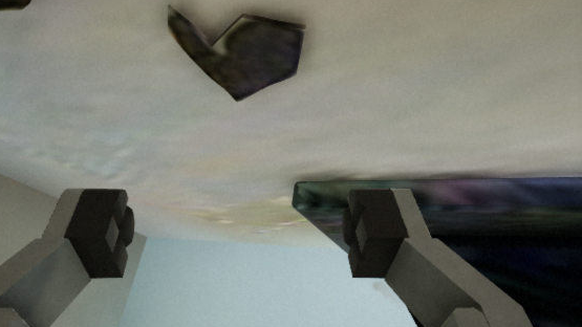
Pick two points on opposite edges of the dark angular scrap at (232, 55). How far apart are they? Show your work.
Actual size ≈ 4.5 cm
Edge pixels: (180, 46), (297, 68)
Size in the image = sqrt((297 - 180)^2 + (68 - 46)^2) = 119 px
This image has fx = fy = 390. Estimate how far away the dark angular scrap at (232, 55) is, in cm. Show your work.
Distance from the camera = focal length * actual size / size in the image = 390 * 4.5 / 119 = 14.7 cm
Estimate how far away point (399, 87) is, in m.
0.148
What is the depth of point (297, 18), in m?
0.128
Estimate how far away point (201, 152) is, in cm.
24.2
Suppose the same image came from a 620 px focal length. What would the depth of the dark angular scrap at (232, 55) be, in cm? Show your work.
Distance from the camera = focal length * actual size / size in the image = 620 * 4.5 / 119 = 23.4 cm
